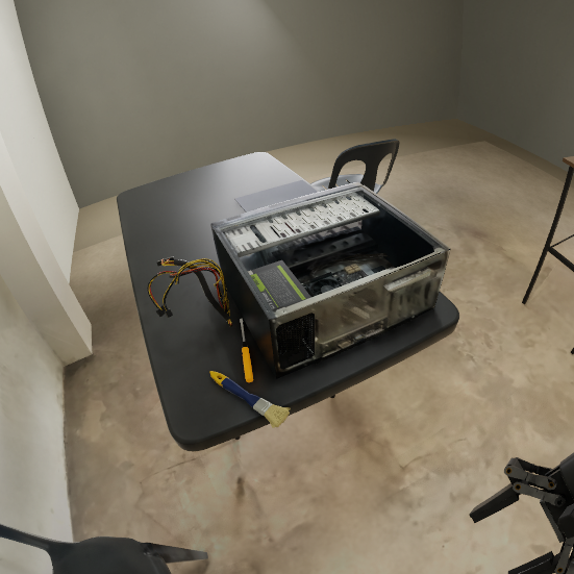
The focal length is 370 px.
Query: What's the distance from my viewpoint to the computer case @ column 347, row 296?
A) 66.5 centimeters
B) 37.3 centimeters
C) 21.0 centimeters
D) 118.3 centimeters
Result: A
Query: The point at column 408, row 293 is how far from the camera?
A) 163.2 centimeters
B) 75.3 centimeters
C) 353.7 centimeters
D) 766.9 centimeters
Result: B
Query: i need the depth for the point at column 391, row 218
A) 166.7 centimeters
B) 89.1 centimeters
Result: B
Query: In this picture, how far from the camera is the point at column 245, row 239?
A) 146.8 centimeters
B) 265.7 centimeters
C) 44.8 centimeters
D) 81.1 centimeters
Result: D
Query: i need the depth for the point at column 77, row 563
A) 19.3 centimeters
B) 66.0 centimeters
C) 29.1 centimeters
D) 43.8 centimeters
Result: B
